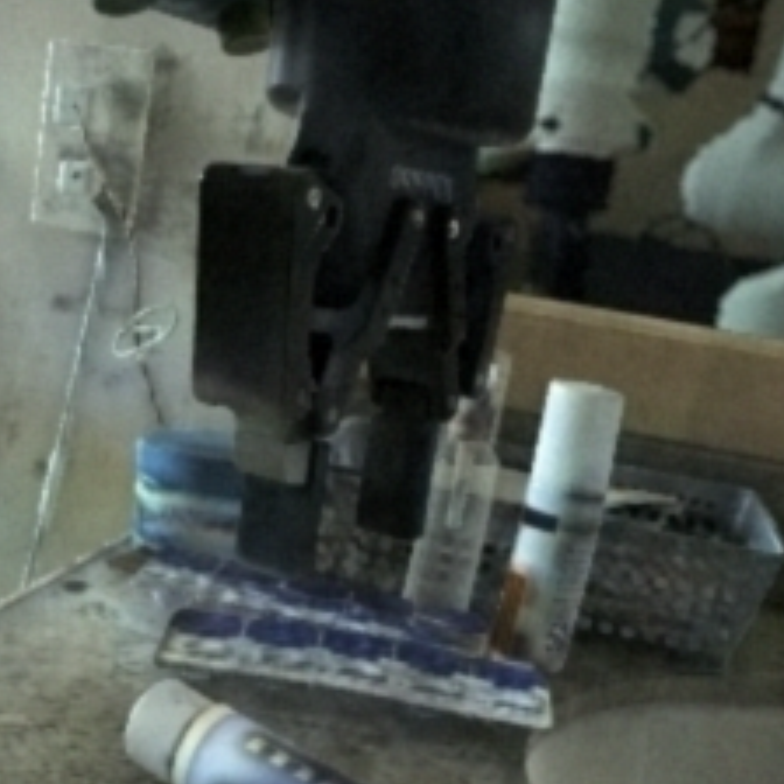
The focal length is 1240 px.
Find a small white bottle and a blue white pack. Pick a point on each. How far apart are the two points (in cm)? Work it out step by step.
Small white bottle: pixel (551, 600), depth: about 53.0 cm
Blue white pack: pixel (211, 652), depth: about 46.8 cm
Gap across the image: about 14.2 cm
Depth gap = 53.0 - 46.8 = 6.2 cm
Straight-line distance = sqrt(gap across the image^2 + depth gap^2) = sqrt(14.2^2 + 6.2^2) = 15.5 cm
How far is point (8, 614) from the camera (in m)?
0.512
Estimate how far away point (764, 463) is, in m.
0.692
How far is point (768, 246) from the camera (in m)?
0.686
